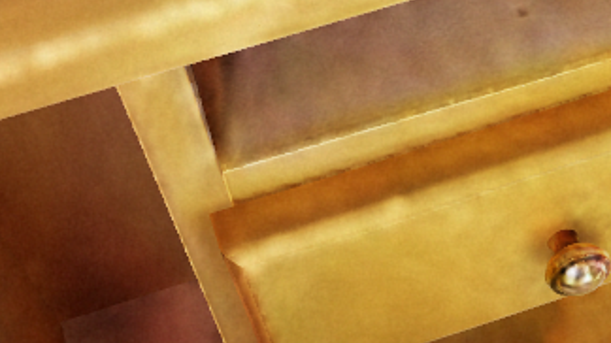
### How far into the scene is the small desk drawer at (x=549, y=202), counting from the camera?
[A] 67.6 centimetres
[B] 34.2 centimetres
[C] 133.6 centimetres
[B] 34.2 centimetres

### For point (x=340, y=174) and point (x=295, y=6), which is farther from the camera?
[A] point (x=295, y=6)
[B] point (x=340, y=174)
[B] point (x=340, y=174)

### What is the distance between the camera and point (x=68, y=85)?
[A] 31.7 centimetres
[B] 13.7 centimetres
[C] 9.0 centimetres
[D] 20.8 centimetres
[D] 20.8 centimetres

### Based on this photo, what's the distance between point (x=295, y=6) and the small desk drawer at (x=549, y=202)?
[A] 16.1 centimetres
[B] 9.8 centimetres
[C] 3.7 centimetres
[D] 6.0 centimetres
[A] 16.1 centimetres

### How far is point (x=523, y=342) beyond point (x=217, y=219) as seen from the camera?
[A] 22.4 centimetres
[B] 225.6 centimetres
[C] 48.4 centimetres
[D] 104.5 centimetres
[A] 22.4 centimetres

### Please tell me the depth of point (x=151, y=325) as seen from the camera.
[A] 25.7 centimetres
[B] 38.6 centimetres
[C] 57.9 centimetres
[C] 57.9 centimetres

